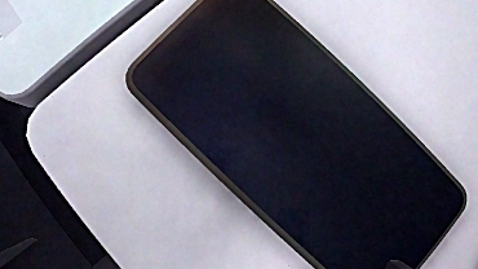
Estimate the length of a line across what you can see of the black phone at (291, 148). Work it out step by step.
True size ≈ 7.6 cm
Edges: (241, 201), (358, 79)
Size in the image = √((358 - 241)² + (201 - 79)²) = 169 px
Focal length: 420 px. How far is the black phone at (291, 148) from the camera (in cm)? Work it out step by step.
Distance from the camera = focal length · true size / size in the image = 420 · 7.6 / 169 = 18.9 cm
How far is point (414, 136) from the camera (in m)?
0.176
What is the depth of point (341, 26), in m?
0.194
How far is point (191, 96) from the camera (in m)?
0.180
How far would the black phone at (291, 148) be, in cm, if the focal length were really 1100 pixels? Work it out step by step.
Distance from the camera = focal length · true size / size in the image = 1100 · 7.6 / 169 = 49.5 cm
